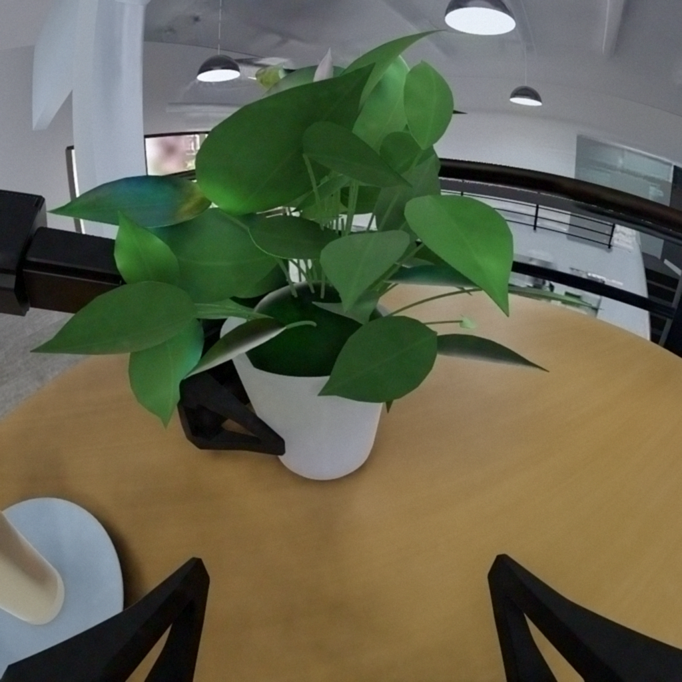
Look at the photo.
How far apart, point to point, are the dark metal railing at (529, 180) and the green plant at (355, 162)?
64.2 centimetres
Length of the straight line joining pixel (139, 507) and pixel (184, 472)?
4.7 centimetres
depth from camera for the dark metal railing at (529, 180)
55.9 centimetres
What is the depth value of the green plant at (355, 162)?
10.7 centimetres
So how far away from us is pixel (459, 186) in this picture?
65.1 centimetres
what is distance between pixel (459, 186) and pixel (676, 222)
48.0 centimetres
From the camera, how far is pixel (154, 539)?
17.6 centimetres
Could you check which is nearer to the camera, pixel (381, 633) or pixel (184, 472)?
pixel (381, 633)
